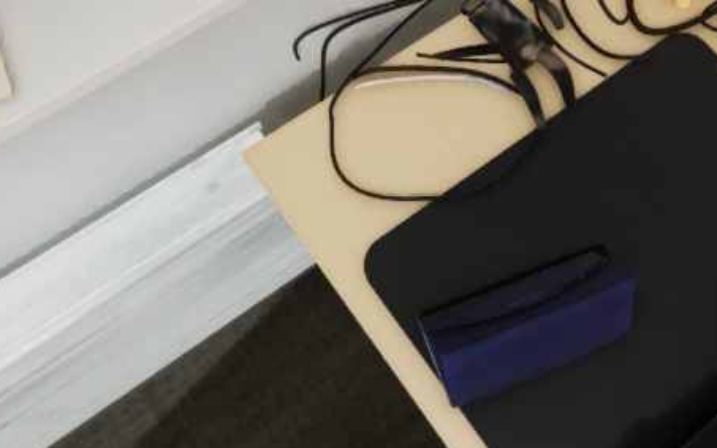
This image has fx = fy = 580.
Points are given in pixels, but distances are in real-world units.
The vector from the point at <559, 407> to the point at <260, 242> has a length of 47 cm.
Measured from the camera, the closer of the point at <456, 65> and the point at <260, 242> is the point at <456, 65>.
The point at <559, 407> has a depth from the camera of 45 cm.
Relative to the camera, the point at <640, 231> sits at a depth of 49 cm.
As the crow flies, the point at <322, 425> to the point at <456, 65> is 86 cm.
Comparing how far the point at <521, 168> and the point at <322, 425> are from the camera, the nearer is the point at <521, 168>.
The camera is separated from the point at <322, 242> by 50 cm.
